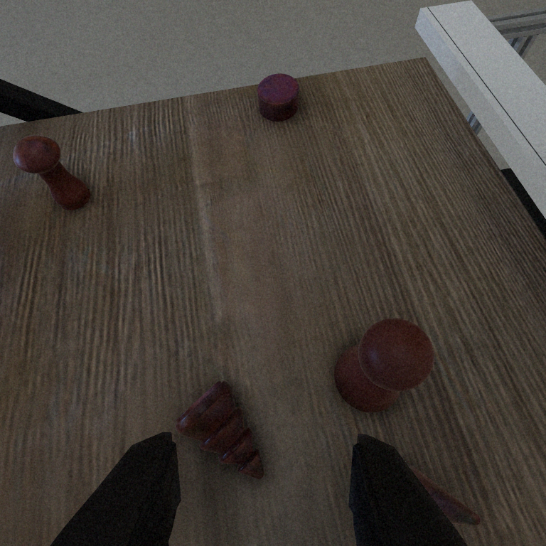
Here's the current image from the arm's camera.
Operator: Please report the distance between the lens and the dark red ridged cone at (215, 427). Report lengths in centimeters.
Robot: 17.0 centimeters.
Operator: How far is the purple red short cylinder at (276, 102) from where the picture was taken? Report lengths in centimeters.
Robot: 28.7 centimeters.
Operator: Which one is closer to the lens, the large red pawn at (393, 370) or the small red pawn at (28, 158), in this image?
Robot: The large red pawn.
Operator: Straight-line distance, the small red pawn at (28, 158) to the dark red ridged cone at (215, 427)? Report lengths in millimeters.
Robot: 204 millimeters.
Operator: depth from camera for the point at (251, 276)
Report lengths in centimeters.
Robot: 23.6 centimeters.
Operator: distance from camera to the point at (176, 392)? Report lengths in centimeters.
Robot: 20.4 centimeters.
